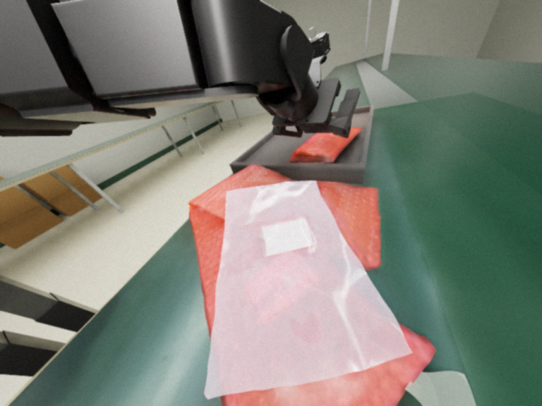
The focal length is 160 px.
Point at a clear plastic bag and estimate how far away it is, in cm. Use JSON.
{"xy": [298, 275], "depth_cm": 16.6}
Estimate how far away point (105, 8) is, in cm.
12.1
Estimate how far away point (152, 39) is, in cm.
12.8
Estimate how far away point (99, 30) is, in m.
0.127
